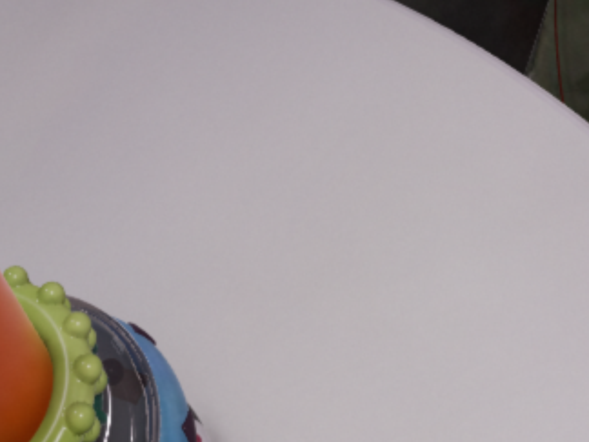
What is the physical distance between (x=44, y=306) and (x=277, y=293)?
16.1 centimetres

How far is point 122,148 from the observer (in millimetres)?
381

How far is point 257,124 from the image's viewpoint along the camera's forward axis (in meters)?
0.391

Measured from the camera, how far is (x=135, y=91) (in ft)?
1.320

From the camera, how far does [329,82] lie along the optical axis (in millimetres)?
407

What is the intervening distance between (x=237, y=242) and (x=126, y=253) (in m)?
0.053

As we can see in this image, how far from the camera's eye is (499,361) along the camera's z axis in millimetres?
325

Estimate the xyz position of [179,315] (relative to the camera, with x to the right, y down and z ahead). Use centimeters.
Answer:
(-5.3, 4.2, 33.2)

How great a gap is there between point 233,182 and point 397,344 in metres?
0.111

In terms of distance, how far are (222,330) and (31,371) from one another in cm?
16.8

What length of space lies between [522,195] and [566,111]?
0.062m

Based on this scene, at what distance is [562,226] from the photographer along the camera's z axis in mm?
360

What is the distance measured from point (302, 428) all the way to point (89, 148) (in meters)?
0.180

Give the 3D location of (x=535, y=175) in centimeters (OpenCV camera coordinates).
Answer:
(11.6, -2.4, 37.5)

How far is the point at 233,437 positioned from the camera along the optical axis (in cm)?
30.5

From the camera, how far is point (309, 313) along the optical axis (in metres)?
0.334

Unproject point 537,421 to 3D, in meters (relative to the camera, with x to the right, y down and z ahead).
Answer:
(0.093, 0.077, 0.312)

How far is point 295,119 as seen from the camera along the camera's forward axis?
39.3cm
